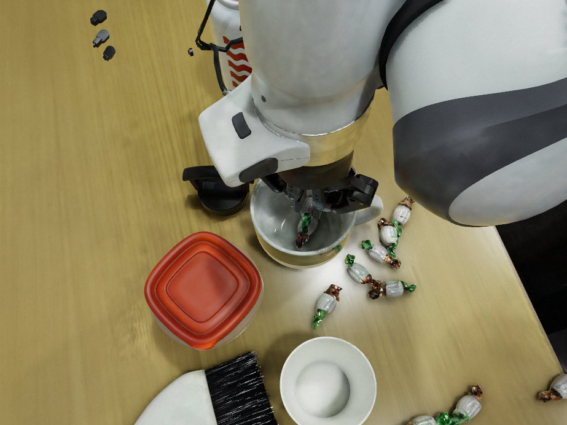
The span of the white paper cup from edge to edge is 3.5 in.
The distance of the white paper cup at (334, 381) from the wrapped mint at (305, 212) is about 7.6 in.
